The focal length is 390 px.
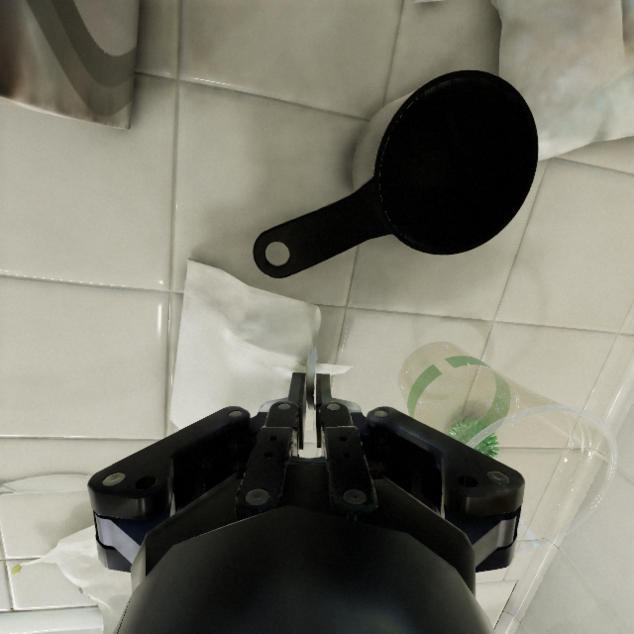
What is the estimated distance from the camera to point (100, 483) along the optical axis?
0.111m

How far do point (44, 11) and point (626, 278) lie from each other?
356 mm

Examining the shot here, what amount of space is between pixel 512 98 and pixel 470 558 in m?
0.175

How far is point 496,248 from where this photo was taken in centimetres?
26.0

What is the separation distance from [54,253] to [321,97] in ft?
0.556

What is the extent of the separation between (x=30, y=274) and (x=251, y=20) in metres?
0.180

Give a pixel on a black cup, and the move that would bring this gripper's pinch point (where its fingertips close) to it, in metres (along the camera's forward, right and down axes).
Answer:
(407,159), offset (0.024, 0.056, -0.130)

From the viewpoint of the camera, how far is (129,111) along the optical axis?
0.631 ft

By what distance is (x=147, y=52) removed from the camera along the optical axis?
0.622ft

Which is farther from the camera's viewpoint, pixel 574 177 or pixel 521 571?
pixel 521 571

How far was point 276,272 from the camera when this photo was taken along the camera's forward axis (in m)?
0.183

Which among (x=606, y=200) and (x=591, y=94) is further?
(x=606, y=200)

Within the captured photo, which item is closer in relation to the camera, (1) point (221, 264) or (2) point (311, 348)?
(2) point (311, 348)

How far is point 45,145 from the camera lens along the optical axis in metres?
0.197

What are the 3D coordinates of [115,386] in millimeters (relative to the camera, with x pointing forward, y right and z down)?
(251, -130, 45)

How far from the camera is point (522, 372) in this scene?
303mm

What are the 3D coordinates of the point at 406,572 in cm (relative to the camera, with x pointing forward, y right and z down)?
(6.1, 1.4, 4.0)

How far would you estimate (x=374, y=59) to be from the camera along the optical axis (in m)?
0.207
